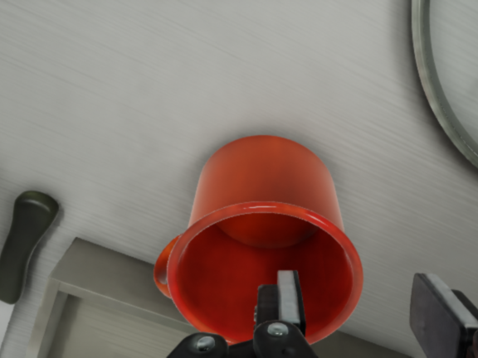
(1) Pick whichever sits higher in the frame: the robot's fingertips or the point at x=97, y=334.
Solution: the robot's fingertips
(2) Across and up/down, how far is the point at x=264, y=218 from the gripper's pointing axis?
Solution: left by 1.2 inches, then down by 0.4 inches
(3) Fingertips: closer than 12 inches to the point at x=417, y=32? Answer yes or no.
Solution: yes
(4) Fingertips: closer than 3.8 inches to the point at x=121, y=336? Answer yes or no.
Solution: no
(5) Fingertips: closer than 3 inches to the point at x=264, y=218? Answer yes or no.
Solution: no
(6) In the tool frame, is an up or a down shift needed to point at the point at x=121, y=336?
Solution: down
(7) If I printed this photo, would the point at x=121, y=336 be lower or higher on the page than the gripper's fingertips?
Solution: lower
